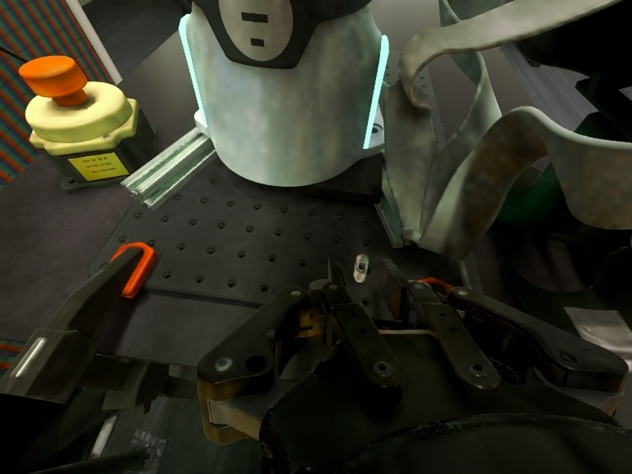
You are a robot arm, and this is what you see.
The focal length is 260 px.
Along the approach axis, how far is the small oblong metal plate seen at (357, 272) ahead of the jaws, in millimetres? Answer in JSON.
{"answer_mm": 25}

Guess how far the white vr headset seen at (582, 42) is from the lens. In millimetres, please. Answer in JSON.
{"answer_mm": 169}

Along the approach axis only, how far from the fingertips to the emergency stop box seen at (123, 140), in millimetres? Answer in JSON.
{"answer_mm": 110}

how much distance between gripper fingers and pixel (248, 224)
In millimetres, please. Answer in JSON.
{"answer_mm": 109}

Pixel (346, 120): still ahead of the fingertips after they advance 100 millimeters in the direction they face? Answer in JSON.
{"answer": false}

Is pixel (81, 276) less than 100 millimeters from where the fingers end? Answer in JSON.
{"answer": false}

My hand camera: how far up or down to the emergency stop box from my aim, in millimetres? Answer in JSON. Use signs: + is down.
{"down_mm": -91}

